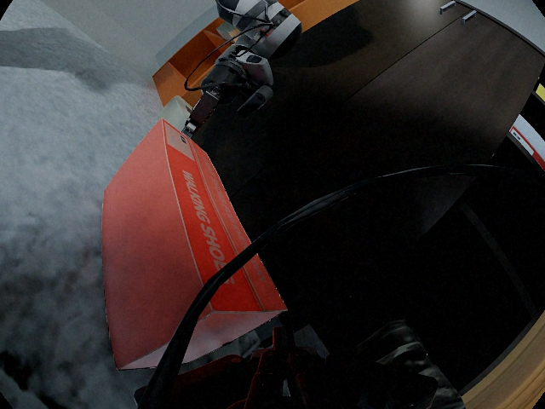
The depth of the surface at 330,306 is 354 mm.
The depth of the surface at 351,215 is 385 mm.
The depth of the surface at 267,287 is 212 mm.
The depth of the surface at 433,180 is 335 mm.
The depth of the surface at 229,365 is 88 mm.
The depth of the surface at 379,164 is 387 mm.
